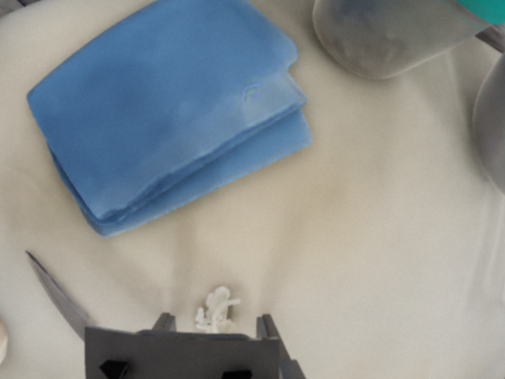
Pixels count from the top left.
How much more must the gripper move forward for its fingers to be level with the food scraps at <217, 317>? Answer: roughly 6 millimetres
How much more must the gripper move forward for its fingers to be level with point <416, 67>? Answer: roughly 16 millimetres
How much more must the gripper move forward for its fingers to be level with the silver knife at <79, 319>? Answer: roughly 10 millimetres
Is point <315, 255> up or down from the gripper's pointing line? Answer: up
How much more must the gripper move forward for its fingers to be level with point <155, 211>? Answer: roughly 10 millimetres
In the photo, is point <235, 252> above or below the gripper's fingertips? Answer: above
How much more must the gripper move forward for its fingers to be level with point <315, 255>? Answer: roughly 15 millimetres
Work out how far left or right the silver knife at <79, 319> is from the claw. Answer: 92 millimetres to the left
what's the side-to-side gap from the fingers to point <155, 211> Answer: 33 millimetres to the left
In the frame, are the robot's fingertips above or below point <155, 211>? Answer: below
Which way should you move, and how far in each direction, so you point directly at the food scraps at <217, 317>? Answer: 1 millimetre to the right, 5 millimetres up
